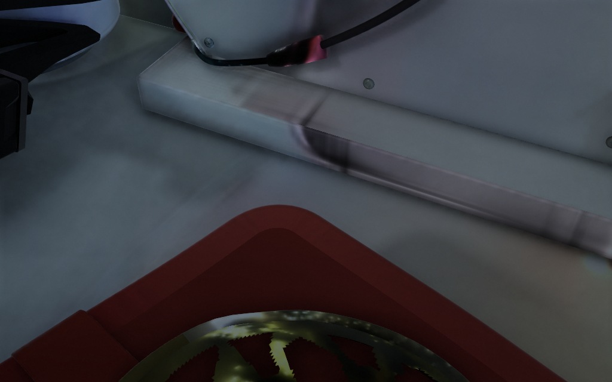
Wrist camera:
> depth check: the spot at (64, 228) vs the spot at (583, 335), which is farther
the spot at (64, 228)
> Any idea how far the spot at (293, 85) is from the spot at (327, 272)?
approx. 16.1 centimetres
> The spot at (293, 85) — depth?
approx. 30.5 centimetres
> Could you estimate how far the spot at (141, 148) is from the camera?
approx. 29.9 centimetres
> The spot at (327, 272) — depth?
approx. 16.1 centimetres
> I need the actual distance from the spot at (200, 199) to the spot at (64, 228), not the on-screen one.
approx. 5.7 centimetres
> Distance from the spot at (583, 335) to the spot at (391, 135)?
approx. 11.0 centimetres
